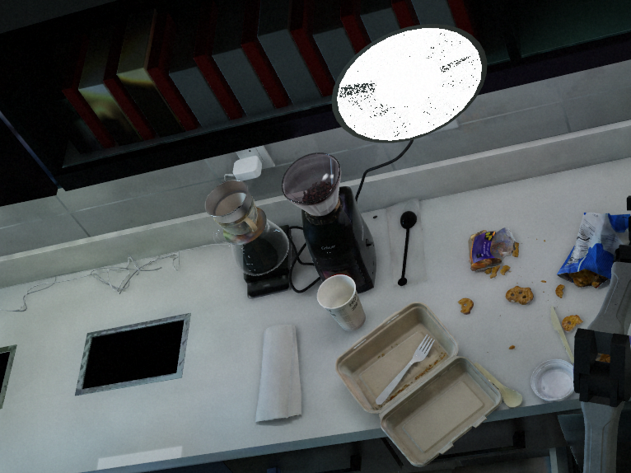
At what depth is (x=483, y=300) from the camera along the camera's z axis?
8.116 ft

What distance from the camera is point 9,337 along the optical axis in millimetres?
2928

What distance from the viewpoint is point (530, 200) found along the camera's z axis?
2593mm

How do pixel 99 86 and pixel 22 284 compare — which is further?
pixel 22 284

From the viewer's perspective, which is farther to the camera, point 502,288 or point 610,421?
point 502,288

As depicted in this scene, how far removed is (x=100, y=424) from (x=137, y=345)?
0.888 feet

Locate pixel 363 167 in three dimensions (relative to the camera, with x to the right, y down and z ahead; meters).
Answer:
(0.112, -0.159, 2.649)

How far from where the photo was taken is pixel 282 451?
2.496 meters

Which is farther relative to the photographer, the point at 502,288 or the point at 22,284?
the point at 22,284

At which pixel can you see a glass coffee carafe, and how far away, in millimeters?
(273,247), 2669 millimeters

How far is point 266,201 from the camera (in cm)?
274.5

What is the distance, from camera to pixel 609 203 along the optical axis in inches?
98.78

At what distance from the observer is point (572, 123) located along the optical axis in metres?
2.511

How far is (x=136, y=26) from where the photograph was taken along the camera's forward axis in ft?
6.851

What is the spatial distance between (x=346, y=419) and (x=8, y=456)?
2.762 feet

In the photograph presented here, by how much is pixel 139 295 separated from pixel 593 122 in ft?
3.846

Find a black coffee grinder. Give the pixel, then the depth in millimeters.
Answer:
[320, 242], 2479 millimeters

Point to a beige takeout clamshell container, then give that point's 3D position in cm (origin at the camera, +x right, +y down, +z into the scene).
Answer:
(431, 428), at (23.5, 39.0, 232.0)

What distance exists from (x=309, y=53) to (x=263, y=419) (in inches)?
34.68

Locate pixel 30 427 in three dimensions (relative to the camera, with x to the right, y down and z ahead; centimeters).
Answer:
(-67.8, 45.3, 271.8)
